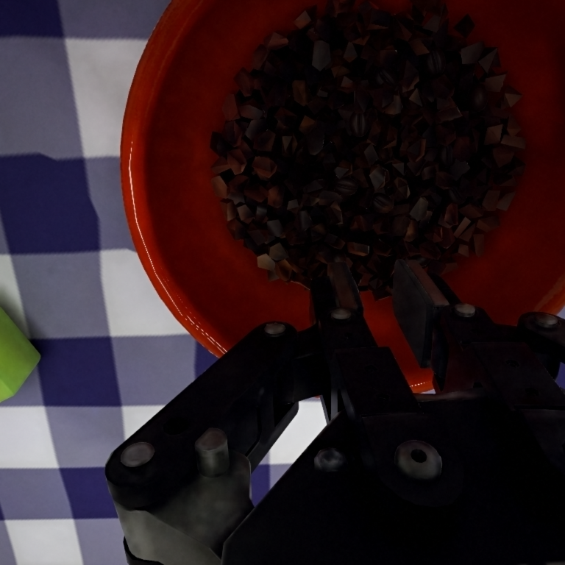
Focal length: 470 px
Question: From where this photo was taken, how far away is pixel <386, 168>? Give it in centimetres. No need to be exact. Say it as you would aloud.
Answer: Nineteen centimetres

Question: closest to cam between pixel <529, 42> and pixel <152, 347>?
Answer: Pixel <529, 42>

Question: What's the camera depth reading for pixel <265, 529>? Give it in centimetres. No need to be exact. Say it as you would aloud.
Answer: Seven centimetres

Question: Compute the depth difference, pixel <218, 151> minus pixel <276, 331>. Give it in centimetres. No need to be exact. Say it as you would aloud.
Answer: Six centimetres

